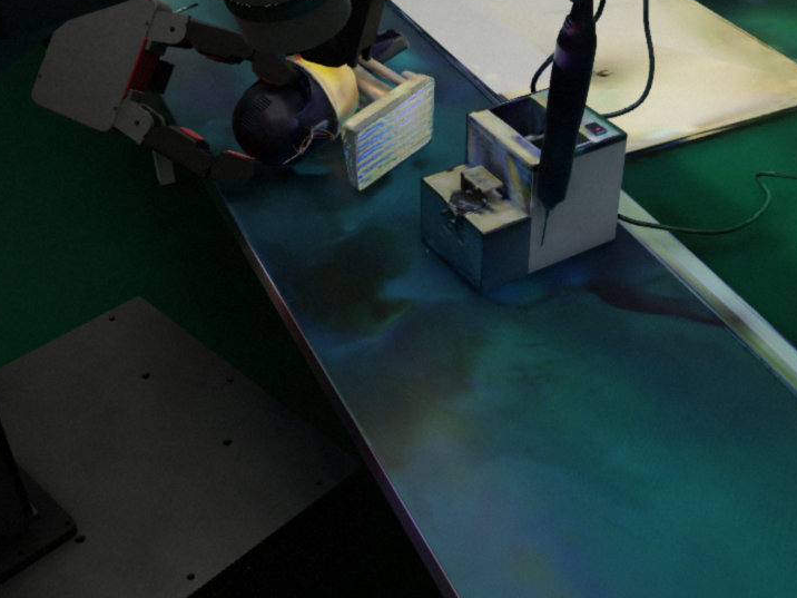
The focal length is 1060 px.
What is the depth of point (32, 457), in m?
1.396
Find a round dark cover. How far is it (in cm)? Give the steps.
Pixel: (258, 138)
Edge pixels: (233, 110), (294, 130)
Size in the image = sqrt((294 - 233)^2 + (130 - 110)^2) = 64 px
True size: about 8.1 cm
Depth = focal length * true size / size in the image = 1060 * 8.1 / 64 = 134.2 cm
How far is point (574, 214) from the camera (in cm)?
119.4
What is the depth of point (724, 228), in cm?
125.3
